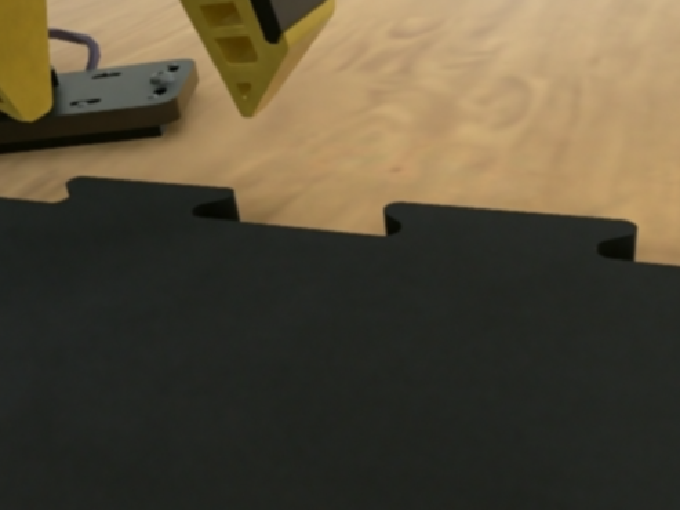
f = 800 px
further back: the surface at x=308, y=335 or the surface at x=87, y=152: The surface at x=87, y=152.
line length the surface at x=353, y=51 to the surface at x=192, y=467: 330 mm.
closer one (the surface at x=192, y=467, the surface at x=87, y=135): The surface at x=192, y=467.
